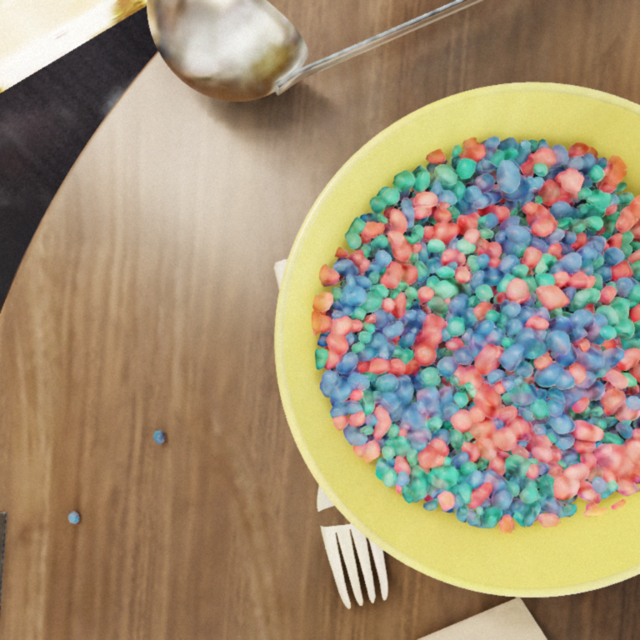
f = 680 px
<question>More than 50 centimetres between the camera and pixel <103, 140>? Reply YES or NO.</question>
<answer>NO</answer>
<question>What's the z-distance of the metal ladle at <218, 45> from the camera? I need it in centimeters. Number only.</question>
<answer>24.0</answer>
<question>Compute the depth of pixel <522, 515> in camera coordinates. I need it in centimeters. Number only.</question>
<answer>25.9</answer>
<question>Tell me which of pixel <258, 267> and pixel <556, 314> sits nearer to the lens.</question>
<answer>pixel <556, 314></answer>
<question>Pixel <457, 182> or pixel <268, 232>, farther from camera?</question>
<answer>pixel <268, 232></answer>
<question>Along the viewing direction, how far away is pixel <562, 174>? I need it in centimeters. Number only.</question>
<answer>25.3</answer>
